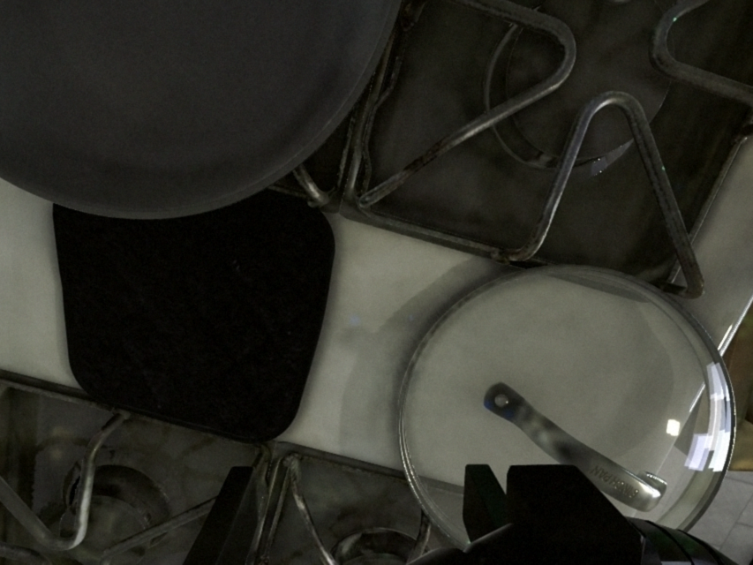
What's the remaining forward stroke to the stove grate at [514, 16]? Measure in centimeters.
around 7.6 cm
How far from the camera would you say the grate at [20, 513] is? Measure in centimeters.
around 22.0 cm
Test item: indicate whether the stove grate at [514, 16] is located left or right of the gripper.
right
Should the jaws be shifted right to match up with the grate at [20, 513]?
nope
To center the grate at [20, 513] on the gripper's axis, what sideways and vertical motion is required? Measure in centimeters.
left: 22.8 cm, down: 10.5 cm
